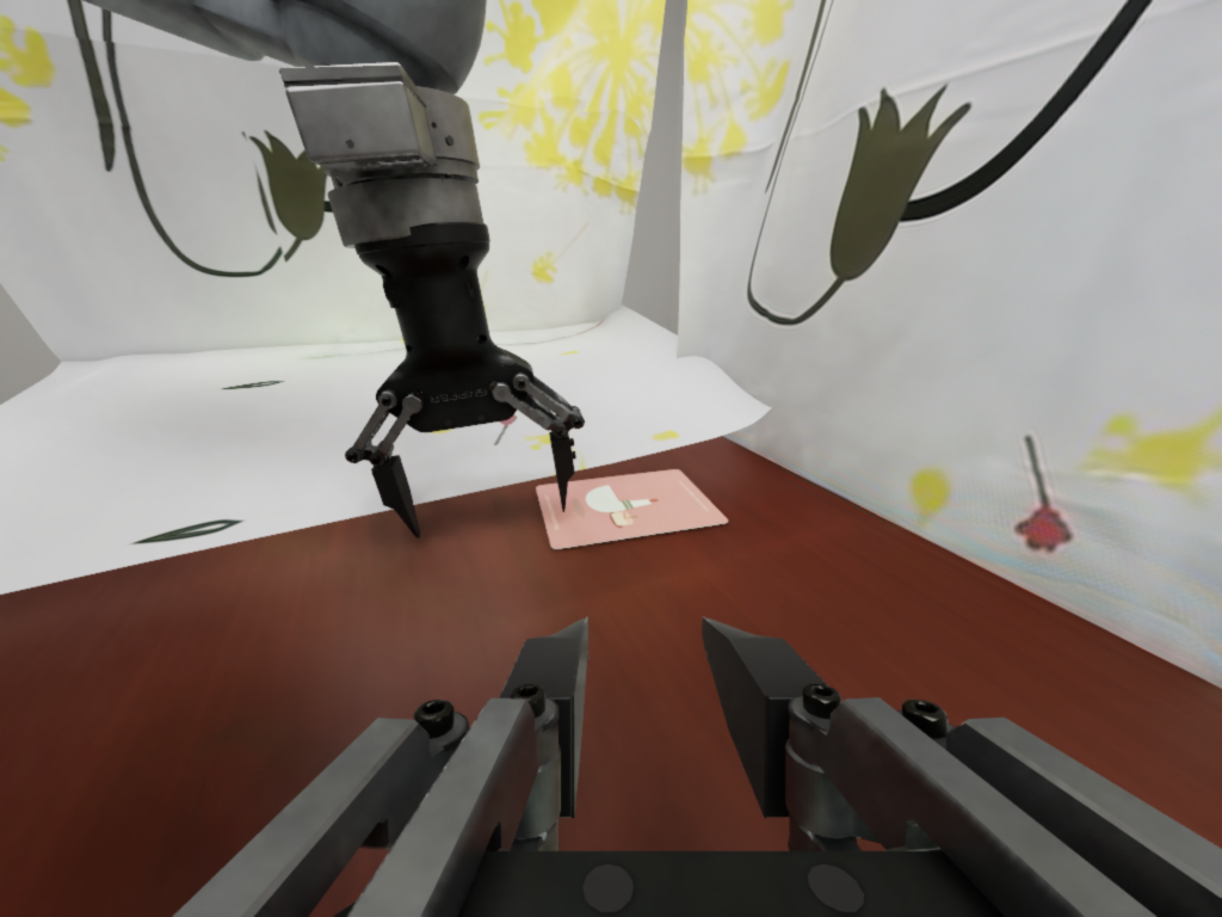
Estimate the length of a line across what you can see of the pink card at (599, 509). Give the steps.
True size: about 13.3 cm
Edge pixels: (543, 518), (702, 493)
Size in the image = sqrt((702 - 543)^2 + (518 - 493)^2) = 161 px
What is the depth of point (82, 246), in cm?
44.2
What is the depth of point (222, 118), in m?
0.42
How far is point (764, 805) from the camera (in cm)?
7.5
